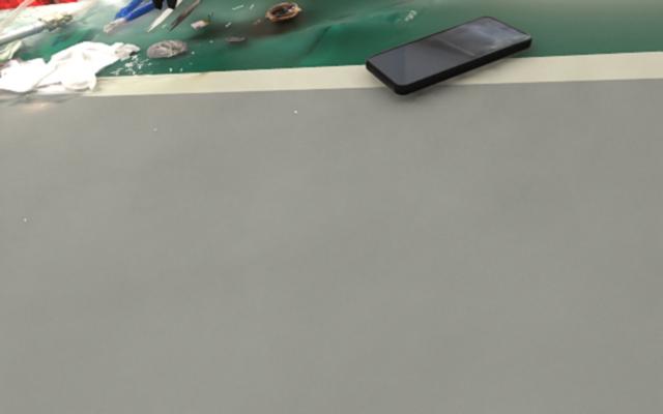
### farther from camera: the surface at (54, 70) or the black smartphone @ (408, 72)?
the surface at (54, 70)

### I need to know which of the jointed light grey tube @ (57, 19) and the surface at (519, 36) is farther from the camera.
It would be the jointed light grey tube @ (57, 19).

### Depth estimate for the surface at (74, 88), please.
Its depth is about 619 millimeters.

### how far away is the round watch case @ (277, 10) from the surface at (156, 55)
They're about 184 millimeters apart.

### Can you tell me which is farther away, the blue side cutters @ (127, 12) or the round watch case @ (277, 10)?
The farther one is the blue side cutters.

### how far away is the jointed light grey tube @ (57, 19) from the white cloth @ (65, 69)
231 millimeters or so.

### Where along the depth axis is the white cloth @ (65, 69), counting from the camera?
I'd say 647 millimeters.

